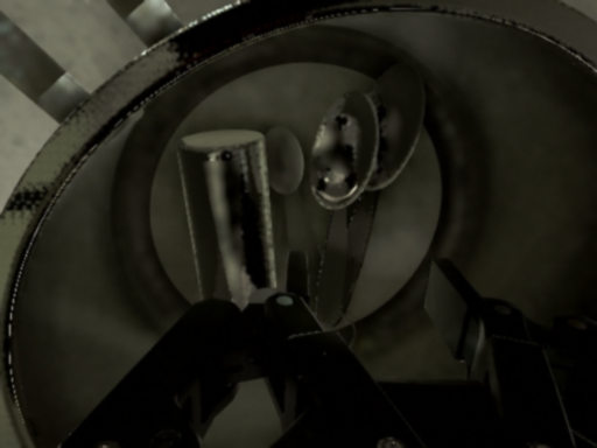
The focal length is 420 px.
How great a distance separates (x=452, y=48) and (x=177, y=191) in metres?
0.12

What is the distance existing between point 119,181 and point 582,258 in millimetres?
167

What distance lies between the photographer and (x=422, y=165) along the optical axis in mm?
189

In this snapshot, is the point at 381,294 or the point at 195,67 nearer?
the point at 195,67

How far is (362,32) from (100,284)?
0.13 m

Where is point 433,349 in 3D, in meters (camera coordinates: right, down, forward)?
(0.063, 0.058, 0.195)

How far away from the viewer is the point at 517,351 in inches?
3.78

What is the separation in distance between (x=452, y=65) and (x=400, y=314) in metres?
0.13

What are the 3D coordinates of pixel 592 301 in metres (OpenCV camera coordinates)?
(0.094, 0.025, 0.134)

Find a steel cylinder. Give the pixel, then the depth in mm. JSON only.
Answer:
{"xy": [225, 197], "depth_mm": 145}

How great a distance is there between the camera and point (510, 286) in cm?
17.1

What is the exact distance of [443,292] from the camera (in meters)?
0.15

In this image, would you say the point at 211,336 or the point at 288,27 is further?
the point at 211,336

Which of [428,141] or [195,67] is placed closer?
[195,67]

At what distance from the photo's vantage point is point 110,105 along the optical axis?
0.220 feet

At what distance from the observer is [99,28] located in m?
0.15

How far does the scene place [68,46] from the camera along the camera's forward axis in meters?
0.15

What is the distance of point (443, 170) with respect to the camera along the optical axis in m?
0.19
